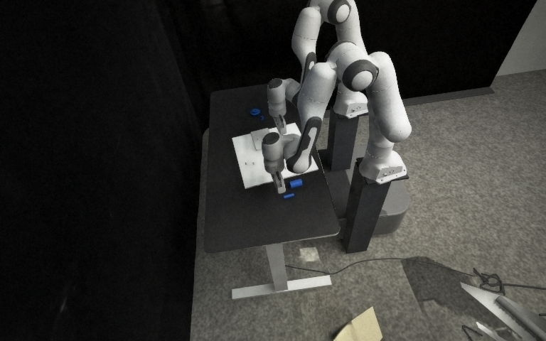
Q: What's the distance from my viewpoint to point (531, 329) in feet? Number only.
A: 5.2
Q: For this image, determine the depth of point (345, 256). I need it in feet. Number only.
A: 6.5
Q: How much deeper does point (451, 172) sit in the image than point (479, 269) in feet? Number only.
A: 1.7
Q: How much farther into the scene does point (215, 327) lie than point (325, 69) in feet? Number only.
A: 2.7
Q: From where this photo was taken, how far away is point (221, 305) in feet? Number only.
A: 6.1
